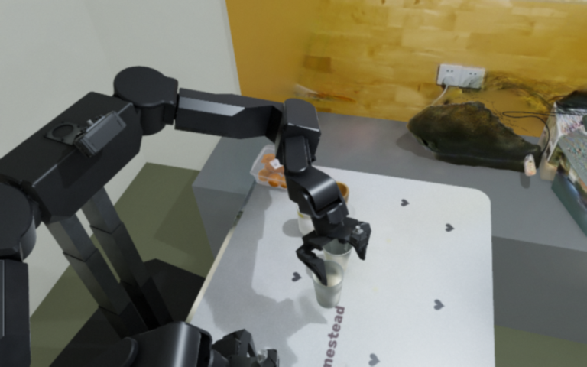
Is the point at [129, 250] located more distant from the camera compared to the point at [562, 160]?
No.
Taking 2.9 m as the threshold, is the point at [442, 154] beyond it from the camera?
No.
Which one is more in the foreground, the point at [235, 337] or the point at [410, 120]?
The point at [235, 337].
